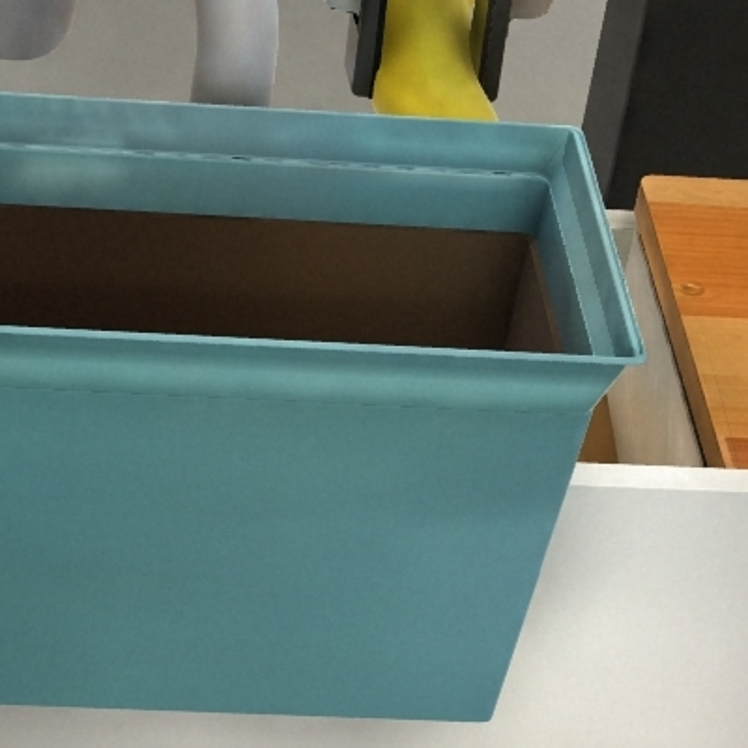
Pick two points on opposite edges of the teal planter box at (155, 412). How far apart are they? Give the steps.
True size ~ 14.5 cm
Edge pixels: (145, 710), (167, 101)
Size in the image = sqrt((167 - 145)**2 + (710 - 101)**2) = 609 px
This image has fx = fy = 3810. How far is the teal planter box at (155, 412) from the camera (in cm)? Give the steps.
Distance = focal length * true size / size in the image = 3810 * 14.5 / 609 = 90.7 cm
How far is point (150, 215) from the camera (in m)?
0.91
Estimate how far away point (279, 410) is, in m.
0.85
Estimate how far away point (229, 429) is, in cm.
85.2
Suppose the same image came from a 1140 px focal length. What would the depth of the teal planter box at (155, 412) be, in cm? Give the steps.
Distance = focal length * true size / size in the image = 1140 * 14.5 / 609 = 27.1 cm
